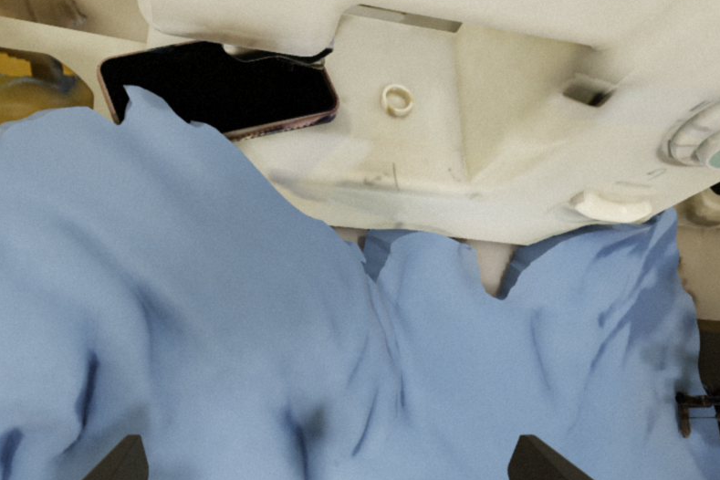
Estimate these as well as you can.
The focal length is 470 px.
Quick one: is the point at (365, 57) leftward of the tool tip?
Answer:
no
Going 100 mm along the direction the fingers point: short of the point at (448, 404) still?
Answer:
yes
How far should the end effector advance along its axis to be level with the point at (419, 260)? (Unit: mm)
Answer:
245 mm
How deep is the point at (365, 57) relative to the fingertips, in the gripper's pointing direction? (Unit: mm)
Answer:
316 mm
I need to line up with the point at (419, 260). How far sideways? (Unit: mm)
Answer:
right by 91 mm
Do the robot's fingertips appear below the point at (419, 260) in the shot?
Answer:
yes
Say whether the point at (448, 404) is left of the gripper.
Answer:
no
